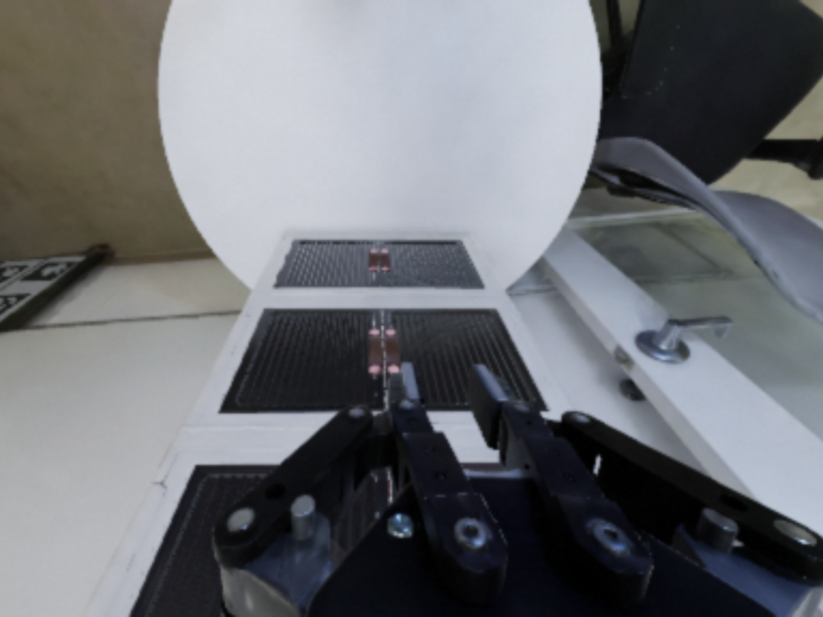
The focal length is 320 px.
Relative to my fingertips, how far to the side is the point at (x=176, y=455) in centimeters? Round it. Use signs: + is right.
-24
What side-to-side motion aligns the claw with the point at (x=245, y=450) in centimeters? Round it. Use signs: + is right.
-17
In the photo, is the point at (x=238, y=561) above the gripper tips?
no
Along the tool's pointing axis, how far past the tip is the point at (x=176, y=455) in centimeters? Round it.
14
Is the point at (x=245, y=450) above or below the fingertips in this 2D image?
below
